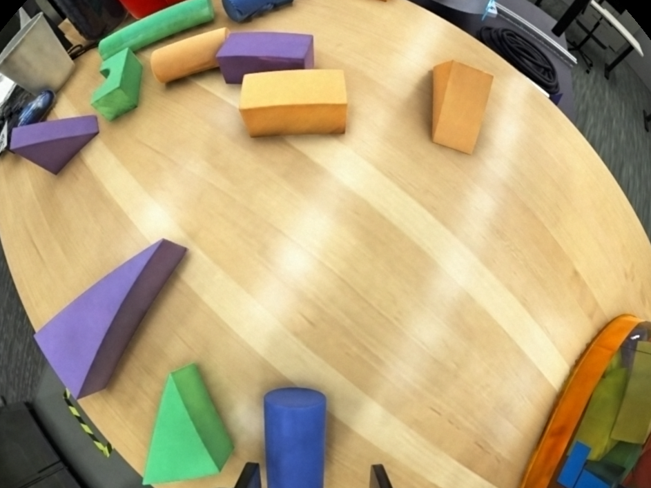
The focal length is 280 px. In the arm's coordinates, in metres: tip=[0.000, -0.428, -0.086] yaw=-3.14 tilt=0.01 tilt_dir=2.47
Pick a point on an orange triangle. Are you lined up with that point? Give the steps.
Orange triangle: pixel (463, 92)
Spot straight below the gripper: (315, 466)
Error right in the picture: about 0.116 m
Error up in the picture: about 0.263 m
Picture right, in the arm's axes = (cos(yaw), sin(yaw)) = (cos(-3.14), sin(-3.14)) = (-1.000, -0.002)
Picture up, in the arm's axes = (-sin(yaw), cos(yaw)) = (0.002, -1.000)
Move = error right * picture right + error up * picture up = 0.116 * (-1.000, -0.002) + 0.263 * (0.002, -1.000) = (-0.115, -0.263) m
Goal = tip + move = (0.000, -0.428) + (-0.115, -0.263) = (-0.115, -0.691) m
Distance to move = sqrt((-0.115)^2 + (-0.263)^2) = 0.287 m
Lined up (within 0.02 m)? 0.287 >= 0.02, so no
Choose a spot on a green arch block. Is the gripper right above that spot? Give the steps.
Green arch block: pixel (128, 65)
Spot straight below the gripper: (315, 466)
Error right in the picture: about -0.196 m
Error up in the picture: about 0.336 m
Picture right, in the arm's axes = (cos(yaw), sin(yaw)) = (cos(-3.14), sin(-3.14)) = (-1.000, -0.002)
Picture up, in the arm's axes = (-sin(yaw), cos(yaw)) = (0.002, -1.000)
Move = error right * picture right + error up * picture up = -0.196 * (-1.000, -0.002) + 0.336 * (0.002, -1.000) = (0.197, -0.336) m
Goal = tip + move = (0.000, -0.428) + (0.197, -0.336) = (0.197, -0.764) m
Distance to move = sqrt(0.197^2 + (-0.336)^2) = 0.389 m
Lined up (within 0.02 m)? 0.389 >= 0.02, so no
